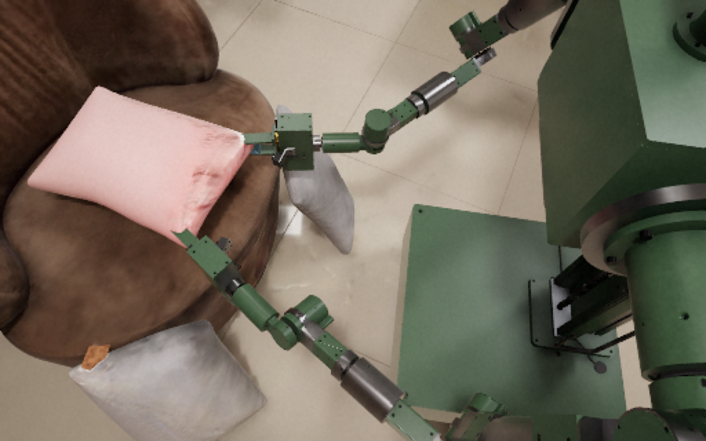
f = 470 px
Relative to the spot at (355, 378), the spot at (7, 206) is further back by 0.305 m.
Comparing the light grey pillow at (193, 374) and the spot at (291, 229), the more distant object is the spot at (291, 229).
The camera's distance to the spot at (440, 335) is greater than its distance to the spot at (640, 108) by 0.699 m.
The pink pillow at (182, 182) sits 0.898 m from the camera.
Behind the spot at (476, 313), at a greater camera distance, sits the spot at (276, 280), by 0.272 m.
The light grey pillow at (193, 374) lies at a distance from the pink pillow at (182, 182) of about 0.388 m.
